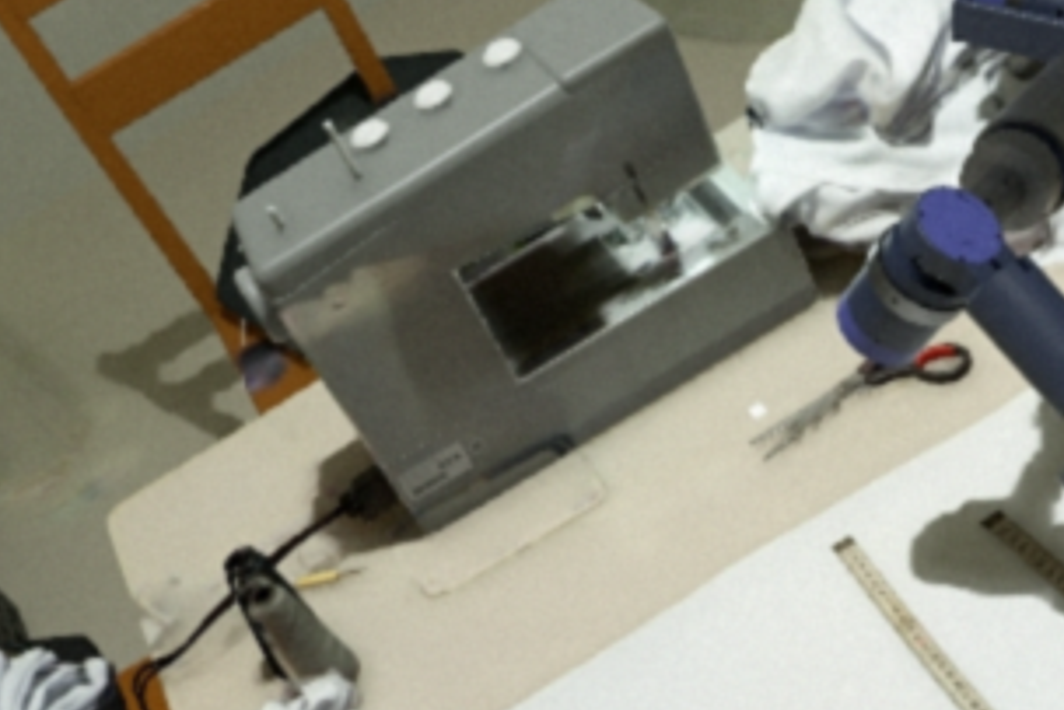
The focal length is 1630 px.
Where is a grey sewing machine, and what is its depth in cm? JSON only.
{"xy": [516, 152], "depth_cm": 116.7}
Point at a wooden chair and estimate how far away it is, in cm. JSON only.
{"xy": [145, 71], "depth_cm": 217.3}
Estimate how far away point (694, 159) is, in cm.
122.9
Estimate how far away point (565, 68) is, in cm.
115.8
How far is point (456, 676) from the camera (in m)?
1.227
